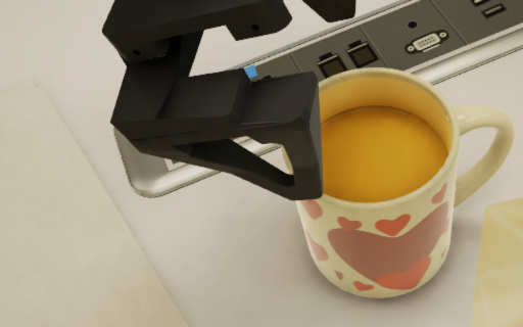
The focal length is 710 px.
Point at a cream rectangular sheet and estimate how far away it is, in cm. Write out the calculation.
Location: (87, 297)
Opposite edges: (65, 311), (140, 269)
Apparent size = √((140 − 65)² + (311 − 269)²) = 86 px
Actual size ≈ 4.9 cm
Distance = focal length × actual size ÷ apparent size = 710 × 4.9 ÷ 86 = 40.5 cm
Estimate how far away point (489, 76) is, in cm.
46.2
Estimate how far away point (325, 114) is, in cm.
37.0
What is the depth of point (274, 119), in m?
0.218
